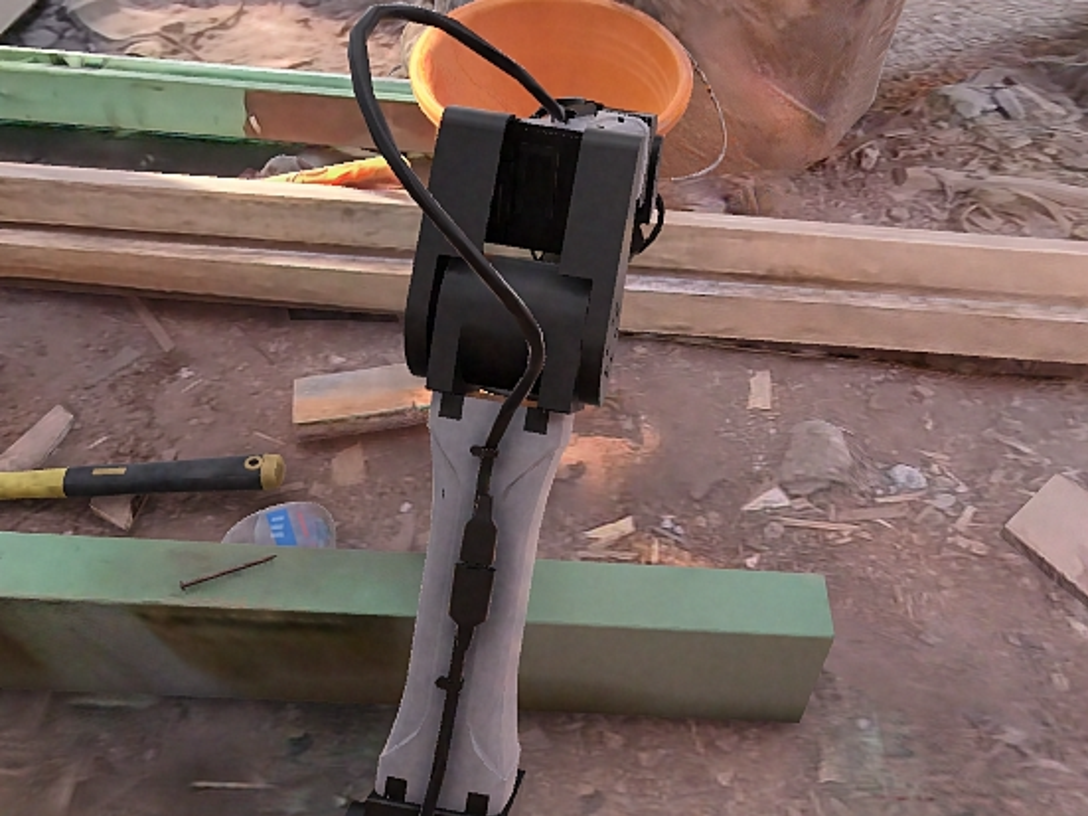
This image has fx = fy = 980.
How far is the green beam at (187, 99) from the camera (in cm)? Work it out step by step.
Real size ≈ 7.4 cm
Edges: (185, 132), (191, 61)
Apparent size = √((191 − 185)² + (132 − 61)²) = 71 px
Distance from the camera = focal length × real size ÷ apparent size = 980 × 7.4 ÷ 71 = 102.1 cm
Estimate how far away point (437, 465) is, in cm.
44.9
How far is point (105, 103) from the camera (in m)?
0.961
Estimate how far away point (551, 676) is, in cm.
66.1
